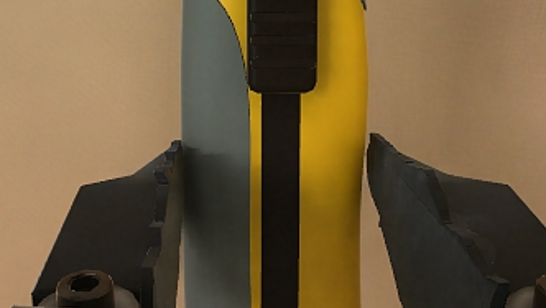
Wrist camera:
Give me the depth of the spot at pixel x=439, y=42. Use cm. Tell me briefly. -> From where the picture was taken, the spot at pixel x=439, y=42 is about 18.7 cm away.
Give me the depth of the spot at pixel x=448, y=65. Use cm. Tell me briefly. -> From where the picture was taken, the spot at pixel x=448, y=65 is about 18.8 cm away.
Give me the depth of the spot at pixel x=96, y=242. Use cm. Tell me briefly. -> From where the picture was taken, the spot at pixel x=96, y=242 is about 8.2 cm away.
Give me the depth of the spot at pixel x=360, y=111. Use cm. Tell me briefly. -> From where the picture was taken, the spot at pixel x=360, y=111 is about 12.0 cm away.
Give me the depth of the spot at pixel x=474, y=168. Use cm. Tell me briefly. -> From where the picture was taken, the spot at pixel x=474, y=168 is about 19.5 cm away.
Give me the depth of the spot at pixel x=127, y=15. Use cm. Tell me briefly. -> From where the picture was taken, the spot at pixel x=127, y=15 is about 18.0 cm away.
